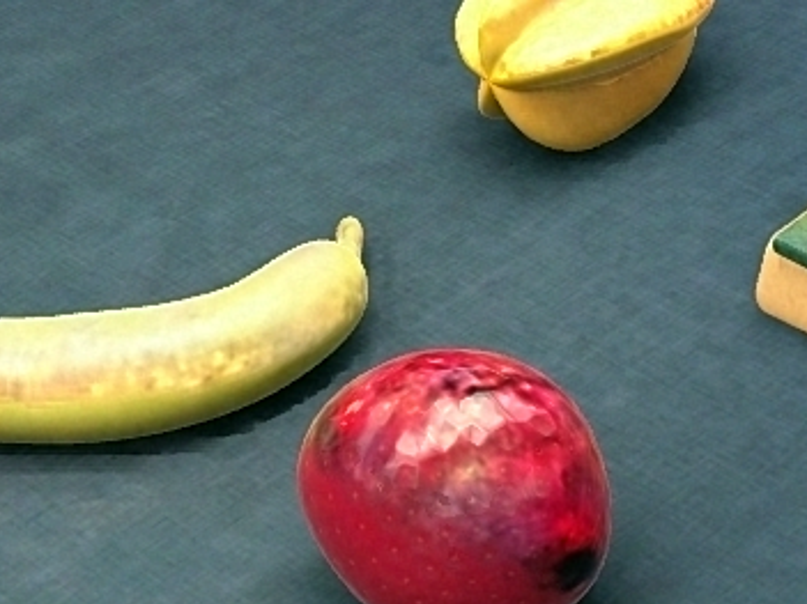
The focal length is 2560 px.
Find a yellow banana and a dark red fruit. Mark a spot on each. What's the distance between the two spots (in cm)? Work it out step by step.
Yellow banana: at (8, 375), depth: about 75.4 cm
Dark red fruit: at (490, 552), depth: about 64.1 cm
Gap in the image plane: about 14.2 cm
Depth gap = 75.4 - 64.1 = 11.3 cm
Straight-line distance = sqrt(gap in the image plane^2 + depth gap^2) = sqrt(14.2^2 + 11.3^2) = 18.1 cm
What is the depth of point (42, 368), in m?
0.753
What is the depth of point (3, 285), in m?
0.844
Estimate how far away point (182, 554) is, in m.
0.730
